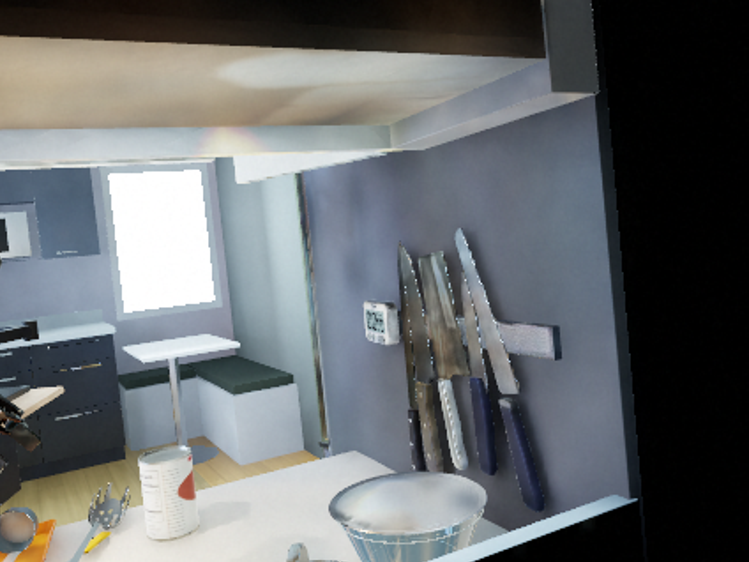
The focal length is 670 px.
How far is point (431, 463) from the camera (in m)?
0.958
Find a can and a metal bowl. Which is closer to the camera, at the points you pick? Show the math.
Can: at (174, 463), depth ≈ 93.0 cm
Metal bowl: at (421, 509), depth ≈ 73.9 cm
Comparison: 73.9 < 93.0
Closer: metal bowl
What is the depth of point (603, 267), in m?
0.663
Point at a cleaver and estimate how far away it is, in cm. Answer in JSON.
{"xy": [447, 343], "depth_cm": 90.2}
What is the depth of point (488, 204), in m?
0.815
